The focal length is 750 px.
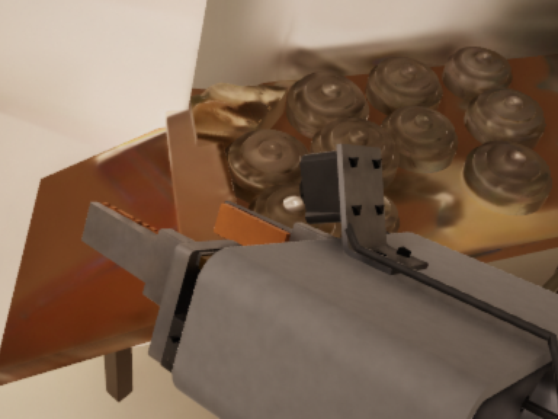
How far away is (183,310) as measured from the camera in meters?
0.226

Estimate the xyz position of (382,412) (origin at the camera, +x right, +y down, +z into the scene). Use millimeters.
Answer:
(24, 47, 177)

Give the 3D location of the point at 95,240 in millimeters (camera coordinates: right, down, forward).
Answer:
(-68, 12, 275)

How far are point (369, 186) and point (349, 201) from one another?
0.015 m

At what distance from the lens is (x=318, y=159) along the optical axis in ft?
0.833

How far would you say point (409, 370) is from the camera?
176 millimetres

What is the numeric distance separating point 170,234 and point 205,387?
0.061 m

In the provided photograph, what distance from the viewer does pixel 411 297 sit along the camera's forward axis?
0.221 metres

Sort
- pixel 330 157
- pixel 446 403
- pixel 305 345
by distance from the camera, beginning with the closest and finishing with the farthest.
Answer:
pixel 446 403, pixel 305 345, pixel 330 157

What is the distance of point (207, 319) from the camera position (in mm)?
208

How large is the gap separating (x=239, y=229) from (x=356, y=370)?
0.521 ft

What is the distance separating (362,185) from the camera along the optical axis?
0.256 meters

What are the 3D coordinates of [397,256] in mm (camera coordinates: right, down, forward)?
(40, 16, 255)

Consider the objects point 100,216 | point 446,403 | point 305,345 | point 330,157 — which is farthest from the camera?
point 100,216

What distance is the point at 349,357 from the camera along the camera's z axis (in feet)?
0.600

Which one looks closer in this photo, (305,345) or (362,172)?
(305,345)

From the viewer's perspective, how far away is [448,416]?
0.168 m

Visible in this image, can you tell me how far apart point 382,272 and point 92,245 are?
0.109 metres

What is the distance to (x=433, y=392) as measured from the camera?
171mm

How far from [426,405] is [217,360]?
0.202ft

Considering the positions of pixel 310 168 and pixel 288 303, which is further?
pixel 310 168

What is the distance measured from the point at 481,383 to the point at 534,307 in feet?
0.287

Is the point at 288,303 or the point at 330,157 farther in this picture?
the point at 330,157
